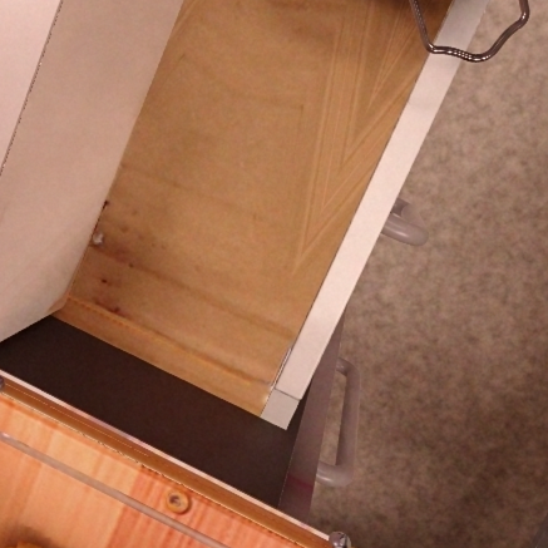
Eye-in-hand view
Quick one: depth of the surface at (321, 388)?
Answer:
Approx. 15.6 in
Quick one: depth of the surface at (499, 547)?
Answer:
Approx. 30.7 in
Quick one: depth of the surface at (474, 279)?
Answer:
Approx. 28.8 in
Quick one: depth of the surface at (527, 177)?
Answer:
Approx. 27.8 in
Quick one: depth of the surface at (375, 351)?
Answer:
Approx. 29.9 in
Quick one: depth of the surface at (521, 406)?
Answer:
Approx. 29.5 in
